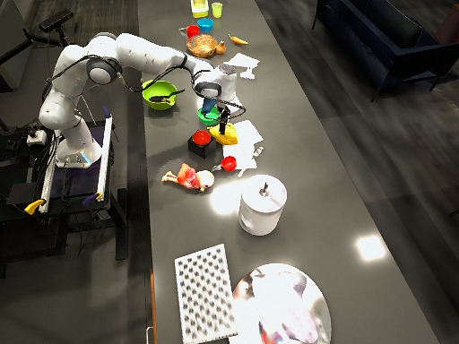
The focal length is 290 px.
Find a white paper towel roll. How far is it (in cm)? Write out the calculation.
Position in the image: (261, 210)
Edges: (241, 197), (281, 213)
Size in pixels = sqrt((281 - 241)^2 + (213 - 197)^2) = 43 px
Real size: about 16.7 cm
Distance from the camera = focal length * real size / size in pixels = 290 * 16.7 / 43 = 112.6 cm
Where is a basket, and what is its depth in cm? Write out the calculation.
Position in the image: (203, 44)
Edges: (188, 47), (217, 44)
Size in pixels = sqrt((217 - 188)^2 + (47 - 44)^2) = 29 px
Real size: about 20.1 cm
Distance from the camera = focal length * real size / size in pixels = 290 * 20.1 / 29 = 201.0 cm
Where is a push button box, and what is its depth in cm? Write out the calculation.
Position in the image: (200, 138)
Edges: (191, 136), (211, 151)
Size in pixels = sqrt((211 - 191)^2 + (151 - 136)^2) = 25 px
Real size: about 12.6 cm
Distance from the camera = focal length * real size / size in pixels = 290 * 12.6 / 25 = 146.2 cm
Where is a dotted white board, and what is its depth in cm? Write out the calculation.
Position in the image: (201, 287)
Edges: (196, 252), (211, 341)
Size in pixels = sqrt((211 - 196)^2 + (341 - 252)^2) = 90 px
Real size: about 30.7 cm
Distance from the camera = focal length * real size / size in pixels = 290 * 30.7 / 90 = 98.9 cm
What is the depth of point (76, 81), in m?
1.072
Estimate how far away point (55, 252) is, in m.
1.913
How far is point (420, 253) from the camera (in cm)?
214.8
